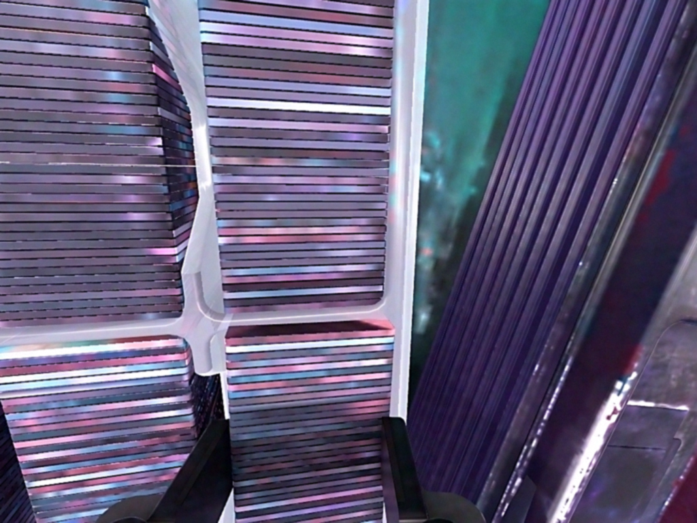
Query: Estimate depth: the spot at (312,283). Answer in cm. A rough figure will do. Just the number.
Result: 10
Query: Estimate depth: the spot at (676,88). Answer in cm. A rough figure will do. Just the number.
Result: 8
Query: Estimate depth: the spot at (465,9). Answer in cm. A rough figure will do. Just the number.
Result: 13
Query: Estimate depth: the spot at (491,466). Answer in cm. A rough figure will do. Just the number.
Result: 12
